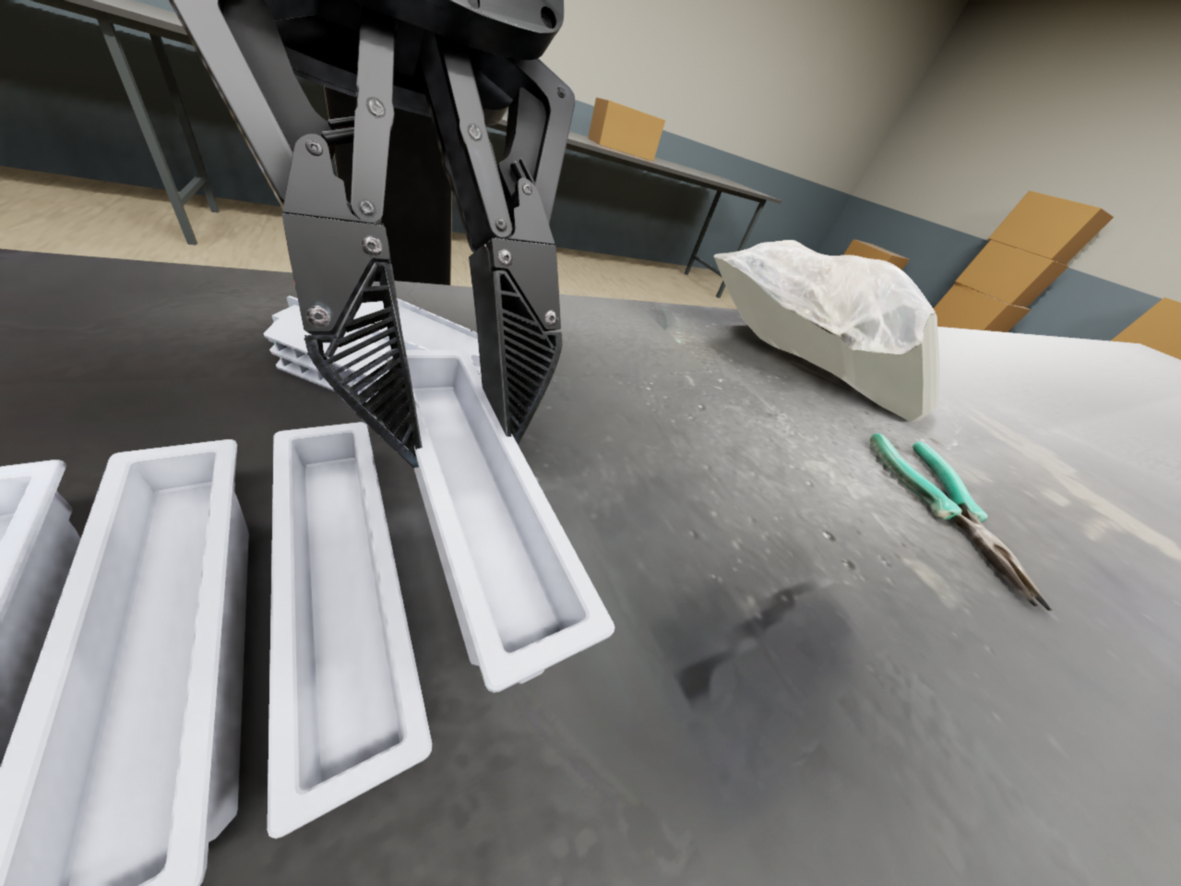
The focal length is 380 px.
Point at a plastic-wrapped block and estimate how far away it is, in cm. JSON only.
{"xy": [814, 305], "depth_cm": 41.1}
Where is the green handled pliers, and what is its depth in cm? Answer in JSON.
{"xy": [963, 518], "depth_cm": 30.1}
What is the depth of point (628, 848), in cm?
12.3
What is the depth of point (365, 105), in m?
0.102
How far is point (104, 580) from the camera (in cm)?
11.2
